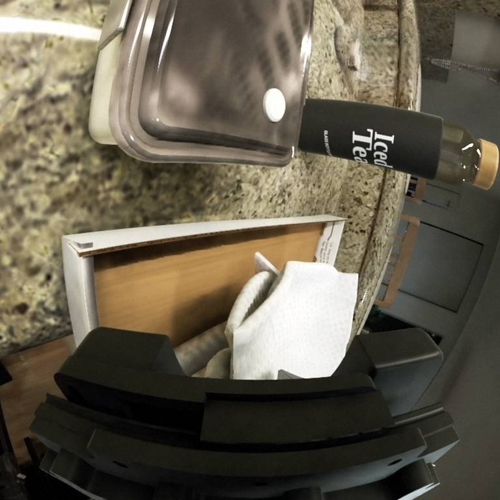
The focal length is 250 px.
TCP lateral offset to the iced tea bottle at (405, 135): Right: 14.4 centimeters
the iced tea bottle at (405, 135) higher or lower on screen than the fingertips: Higher
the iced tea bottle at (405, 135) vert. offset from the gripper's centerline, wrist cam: Up: 16.1 centimeters
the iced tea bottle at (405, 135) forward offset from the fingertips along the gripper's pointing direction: 10.7 centimeters
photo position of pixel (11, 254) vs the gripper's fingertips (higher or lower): Higher
